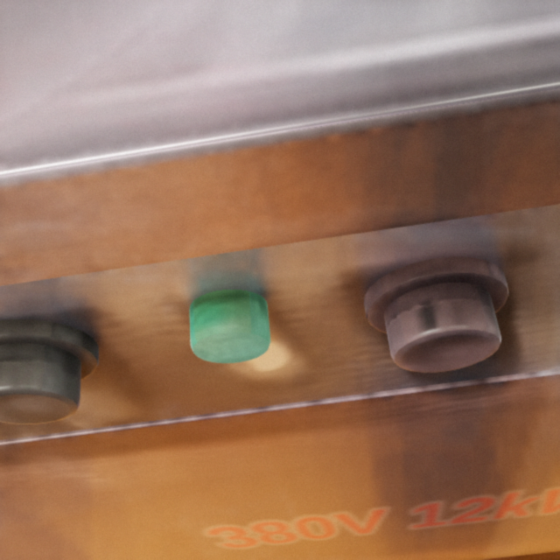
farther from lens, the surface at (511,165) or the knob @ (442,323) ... the knob @ (442,323)
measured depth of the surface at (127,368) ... 0.239m
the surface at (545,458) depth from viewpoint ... 0.386m
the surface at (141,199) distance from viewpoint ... 0.140m
